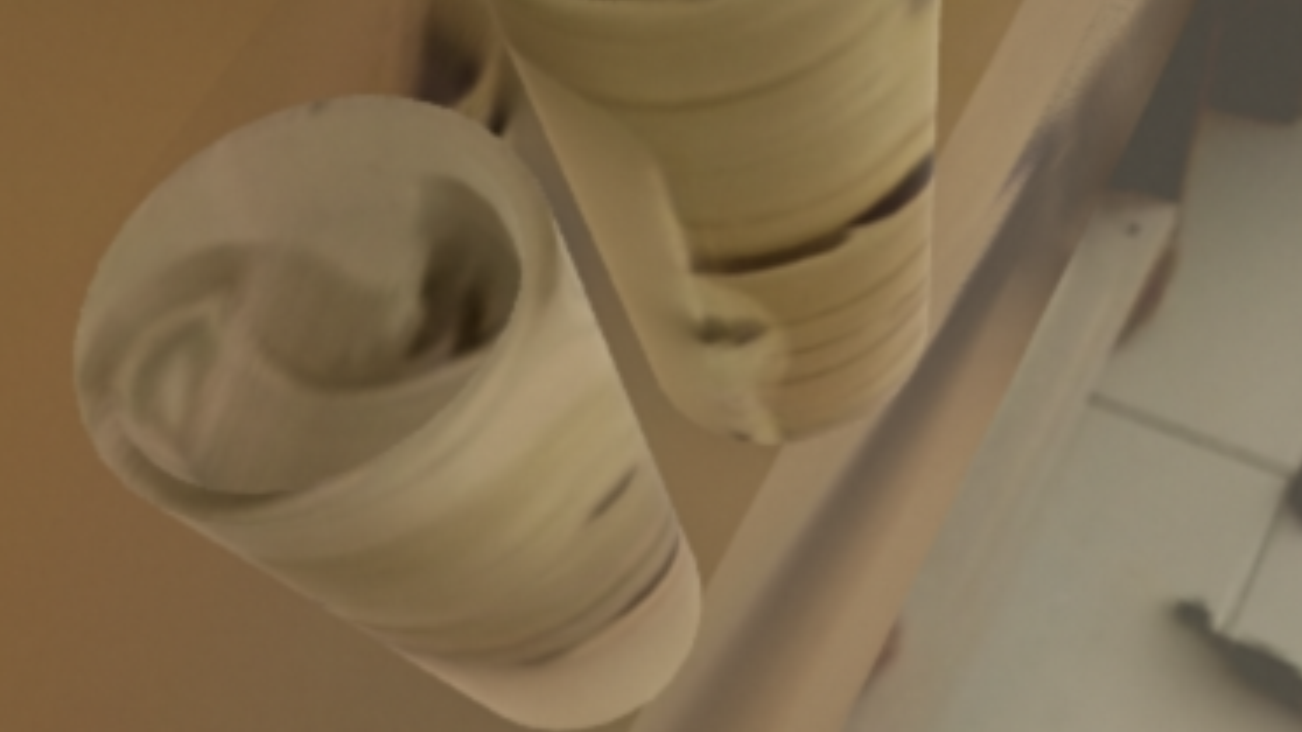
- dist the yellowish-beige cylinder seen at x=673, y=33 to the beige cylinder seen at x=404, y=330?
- roughly 79 millimetres
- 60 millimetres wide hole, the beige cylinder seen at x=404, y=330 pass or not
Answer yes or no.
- no
